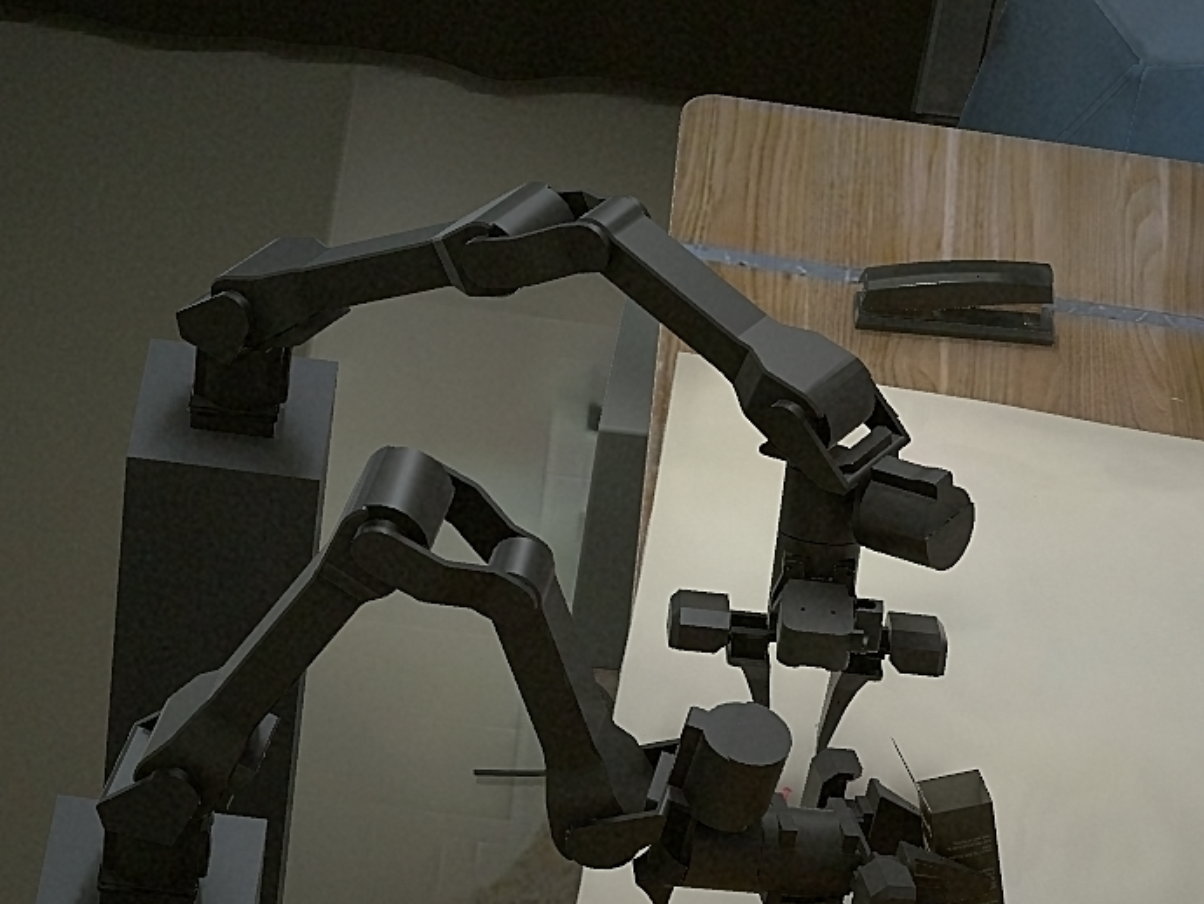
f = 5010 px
closer to camera: the black stapler at column 901, row 308 or the black box at column 958, row 815? Reply in plain English. Answer: the black box
Compute the norm of the vector from the black stapler at column 901, row 308 to the black box at column 958, row 815. Reply in plain English. Answer: It comes to 0.8 metres.
Compared to 0.025 metres, is the black stapler at column 901, row 308 wider? Answer yes or no. Answer: Yes.
